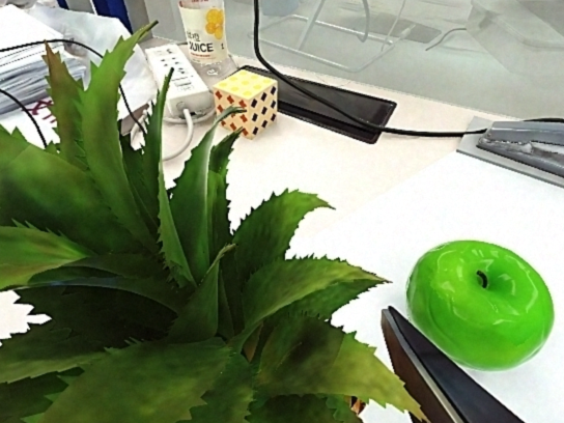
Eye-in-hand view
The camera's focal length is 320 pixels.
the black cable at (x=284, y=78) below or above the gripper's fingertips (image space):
above
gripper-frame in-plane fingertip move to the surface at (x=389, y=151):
0.162 m to the right, 0.037 m down
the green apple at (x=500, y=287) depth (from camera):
0.189 m
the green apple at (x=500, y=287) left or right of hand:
right
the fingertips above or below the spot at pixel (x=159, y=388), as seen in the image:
above
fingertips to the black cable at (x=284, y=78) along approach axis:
0.364 m
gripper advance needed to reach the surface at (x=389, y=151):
0.291 m
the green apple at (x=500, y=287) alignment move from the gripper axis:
0.149 m to the right, 0.046 m down
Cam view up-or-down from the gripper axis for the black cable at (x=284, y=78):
up
